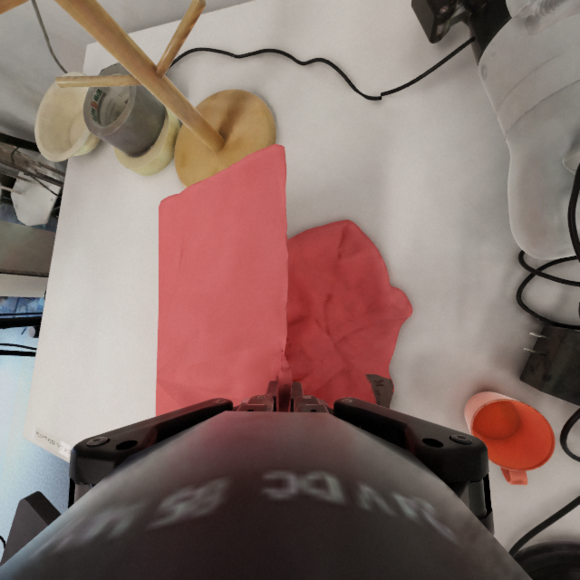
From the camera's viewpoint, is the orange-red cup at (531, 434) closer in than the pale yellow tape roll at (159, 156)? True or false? True
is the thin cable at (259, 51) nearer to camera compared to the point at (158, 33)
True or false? True
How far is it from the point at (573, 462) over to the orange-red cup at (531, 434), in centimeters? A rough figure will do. 5
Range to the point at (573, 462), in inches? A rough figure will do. 9
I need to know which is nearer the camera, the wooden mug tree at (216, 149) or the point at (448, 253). point at (448, 253)
